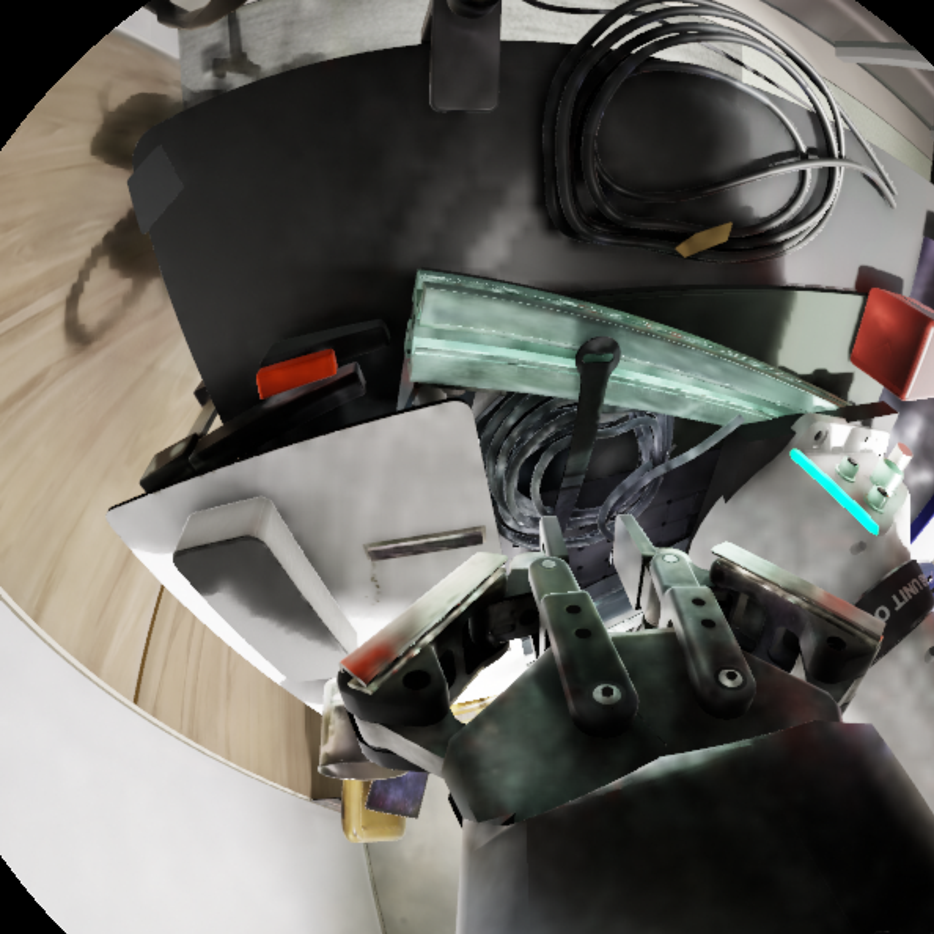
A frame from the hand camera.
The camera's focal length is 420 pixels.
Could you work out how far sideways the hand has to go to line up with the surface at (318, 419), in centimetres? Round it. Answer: left: 13 cm
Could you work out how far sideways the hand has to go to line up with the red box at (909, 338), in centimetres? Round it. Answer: right: 27 cm
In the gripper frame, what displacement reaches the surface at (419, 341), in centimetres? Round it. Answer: left: 7 cm, up: 8 cm and forward: 2 cm
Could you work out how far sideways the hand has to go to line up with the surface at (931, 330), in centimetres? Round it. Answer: right: 28 cm
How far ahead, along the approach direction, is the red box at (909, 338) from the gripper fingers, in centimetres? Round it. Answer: 8 cm
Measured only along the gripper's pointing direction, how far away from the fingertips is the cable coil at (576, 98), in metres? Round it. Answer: 0.03 m
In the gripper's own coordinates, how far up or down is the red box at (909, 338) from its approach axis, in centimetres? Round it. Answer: up: 12 cm
